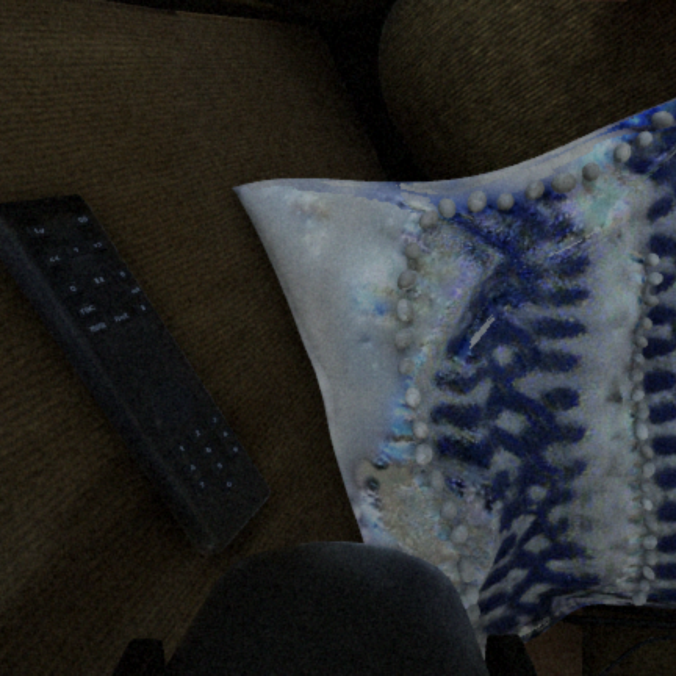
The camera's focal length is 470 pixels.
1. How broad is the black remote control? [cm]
4.4 centimeters
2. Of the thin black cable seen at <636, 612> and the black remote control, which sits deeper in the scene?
the thin black cable
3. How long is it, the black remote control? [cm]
17.7 centimeters
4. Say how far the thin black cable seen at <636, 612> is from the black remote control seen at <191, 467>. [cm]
34.4 centimeters
